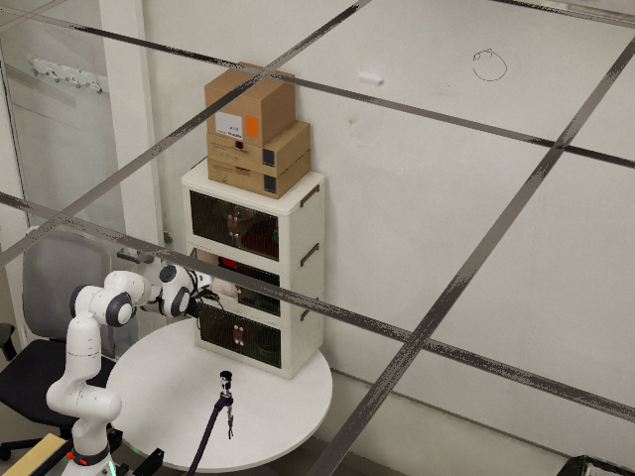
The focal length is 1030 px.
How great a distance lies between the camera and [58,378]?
4.521 m

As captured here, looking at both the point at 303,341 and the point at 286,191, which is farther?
the point at 303,341

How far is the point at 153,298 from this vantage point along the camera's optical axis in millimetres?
3686

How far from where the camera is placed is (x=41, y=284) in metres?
4.601

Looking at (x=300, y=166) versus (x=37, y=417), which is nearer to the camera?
(x=300, y=166)

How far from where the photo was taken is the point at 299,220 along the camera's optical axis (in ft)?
12.582

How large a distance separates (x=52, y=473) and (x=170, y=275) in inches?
31.79

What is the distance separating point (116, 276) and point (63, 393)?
415 mm

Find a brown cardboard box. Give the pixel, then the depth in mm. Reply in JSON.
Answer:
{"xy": [259, 182], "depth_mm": 3791}

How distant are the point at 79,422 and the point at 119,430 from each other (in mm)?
365

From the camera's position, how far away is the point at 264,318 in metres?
4.082

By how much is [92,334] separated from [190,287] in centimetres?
54.2

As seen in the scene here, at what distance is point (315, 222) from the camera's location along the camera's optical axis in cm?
396.9

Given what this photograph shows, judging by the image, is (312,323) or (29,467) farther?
(312,323)

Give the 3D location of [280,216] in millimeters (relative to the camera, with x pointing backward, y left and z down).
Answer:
(-3761, 136, -78)

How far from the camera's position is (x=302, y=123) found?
12.641ft

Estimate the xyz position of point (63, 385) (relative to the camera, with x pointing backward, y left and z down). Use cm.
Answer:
(-334.2, 82.5, 47.7)

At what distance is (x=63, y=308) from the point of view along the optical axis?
4612 millimetres
